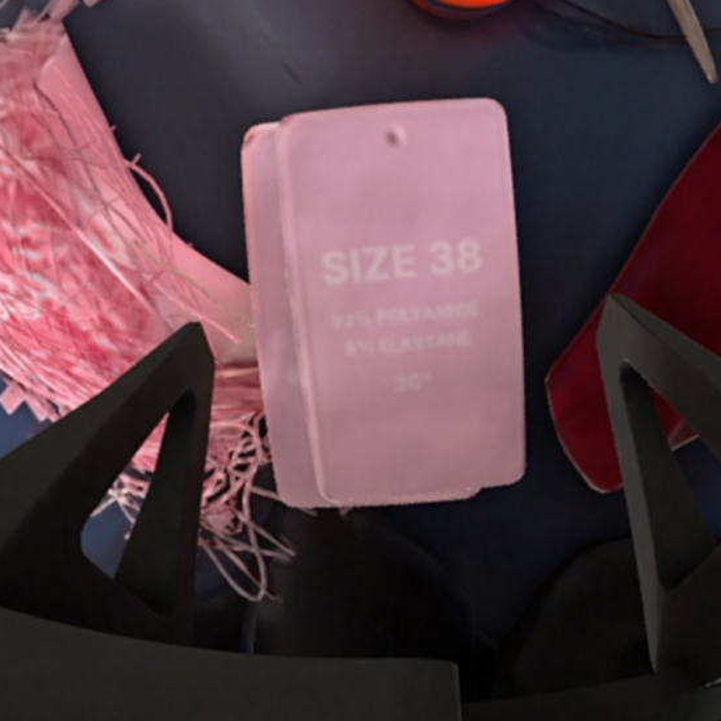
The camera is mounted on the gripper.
In terms of distance to the camera, which is greater: the surface at (367, 310) or the surface at (411, 592)?
surface at (411, 592)
Camera distance of the surface at (310, 355) (cm)? Just the number.
11.7
What's the camera depth reading for the surface at (462, 719) (cm)? Just the number.
7.4
Say the depth of the surface at (377, 523). [cm] Just the number.
15.0
For the surface at (126, 613) and the surface at (313, 561), which is farther from the camera?
surface at (313, 561)
Please give distance of the surface at (411, 592) from the surface at (462, 719). [cm] Just the number.
7.1
How far from the surface at (313, 561) is the surface at (126, 613) (cm)? Just the number.
7.0
